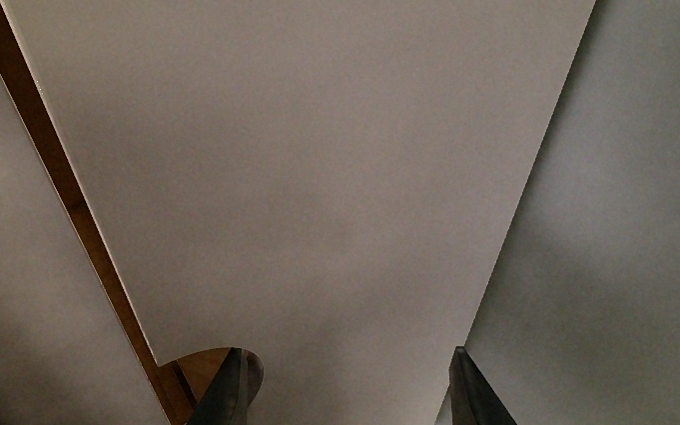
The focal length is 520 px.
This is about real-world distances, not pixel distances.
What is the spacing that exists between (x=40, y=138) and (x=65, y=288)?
0.946 feet

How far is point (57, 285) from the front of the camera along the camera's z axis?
0.09 meters

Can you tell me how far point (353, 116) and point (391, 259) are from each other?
0.05 meters

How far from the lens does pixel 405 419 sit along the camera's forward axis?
0.21 metres

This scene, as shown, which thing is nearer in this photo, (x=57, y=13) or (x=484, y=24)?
(x=57, y=13)

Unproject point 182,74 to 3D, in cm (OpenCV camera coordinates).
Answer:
(-1.9, -1.6, 6.1)

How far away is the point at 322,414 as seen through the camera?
0.15m

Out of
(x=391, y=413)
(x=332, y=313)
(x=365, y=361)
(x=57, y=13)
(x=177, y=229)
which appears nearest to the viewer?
(x=57, y=13)

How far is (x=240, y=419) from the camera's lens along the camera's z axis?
4.21 inches

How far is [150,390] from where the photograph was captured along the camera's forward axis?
120mm

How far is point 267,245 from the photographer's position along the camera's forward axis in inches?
3.55

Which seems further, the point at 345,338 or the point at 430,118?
the point at 345,338

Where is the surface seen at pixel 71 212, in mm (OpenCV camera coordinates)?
(-193, 0, 371)

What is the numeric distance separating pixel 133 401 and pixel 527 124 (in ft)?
0.36

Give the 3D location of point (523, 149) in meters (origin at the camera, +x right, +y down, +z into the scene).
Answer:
(0.043, -0.015, 0.123)

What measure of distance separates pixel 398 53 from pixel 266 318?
0.186 ft

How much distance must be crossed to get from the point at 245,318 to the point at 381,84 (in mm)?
51

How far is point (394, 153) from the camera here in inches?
3.74

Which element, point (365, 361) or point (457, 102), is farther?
point (365, 361)

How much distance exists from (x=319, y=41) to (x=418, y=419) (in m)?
0.19

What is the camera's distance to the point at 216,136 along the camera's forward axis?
0.07 m

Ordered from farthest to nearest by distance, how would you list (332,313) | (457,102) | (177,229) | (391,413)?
(391,413) → (332,313) → (457,102) → (177,229)

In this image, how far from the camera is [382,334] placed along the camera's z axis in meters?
0.14
